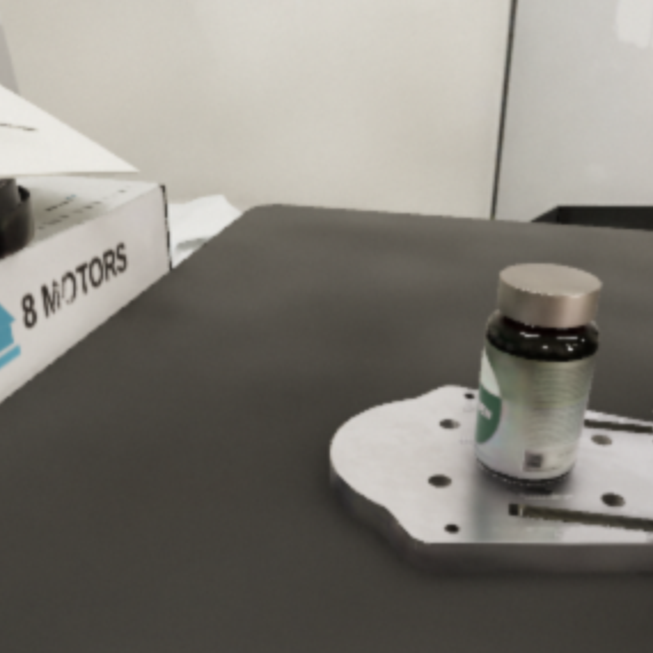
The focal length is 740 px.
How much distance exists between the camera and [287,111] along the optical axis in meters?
1.81

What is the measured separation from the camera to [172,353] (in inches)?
25.32

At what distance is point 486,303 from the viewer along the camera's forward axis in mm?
763

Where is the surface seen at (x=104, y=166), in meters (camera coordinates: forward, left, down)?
(0.672, 0.181, -0.127)

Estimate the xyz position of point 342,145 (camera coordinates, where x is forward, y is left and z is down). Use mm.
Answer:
(1826, -49, -407)

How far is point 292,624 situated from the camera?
34.3 cm

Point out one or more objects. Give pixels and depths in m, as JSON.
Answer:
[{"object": "bottle", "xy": [530, 372], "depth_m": 0.389}]

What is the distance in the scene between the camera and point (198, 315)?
2.388 feet

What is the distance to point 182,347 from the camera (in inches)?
25.86

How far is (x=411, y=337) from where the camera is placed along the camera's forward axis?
67.7cm

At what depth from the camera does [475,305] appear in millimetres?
757
